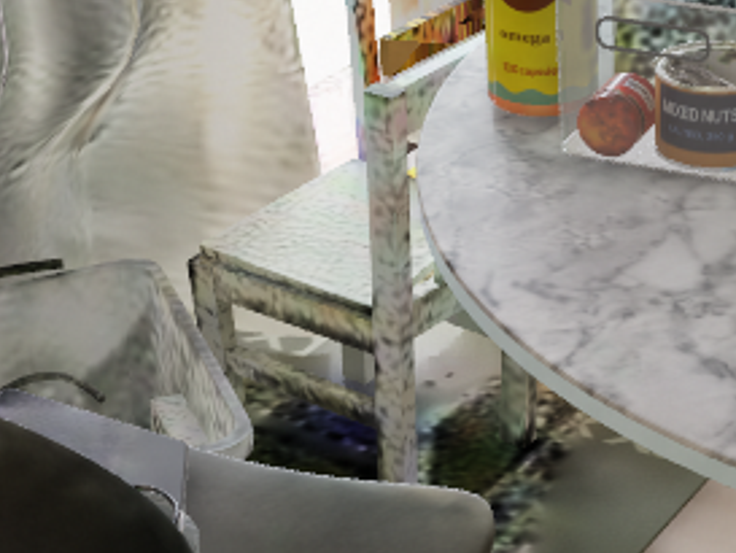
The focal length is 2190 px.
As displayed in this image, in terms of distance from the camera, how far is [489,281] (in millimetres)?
1350

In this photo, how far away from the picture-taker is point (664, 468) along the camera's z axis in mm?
2491

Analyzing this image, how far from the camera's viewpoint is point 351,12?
255.0 cm

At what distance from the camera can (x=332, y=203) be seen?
2.529 meters

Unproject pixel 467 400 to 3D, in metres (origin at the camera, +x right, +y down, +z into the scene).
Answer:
(0.120, 0.150, 2.652)

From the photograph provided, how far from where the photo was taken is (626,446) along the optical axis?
99.90 inches

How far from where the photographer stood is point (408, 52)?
2.587 meters

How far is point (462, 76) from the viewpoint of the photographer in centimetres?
164.0

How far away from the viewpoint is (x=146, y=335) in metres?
2.533

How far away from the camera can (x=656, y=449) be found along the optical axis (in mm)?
1196
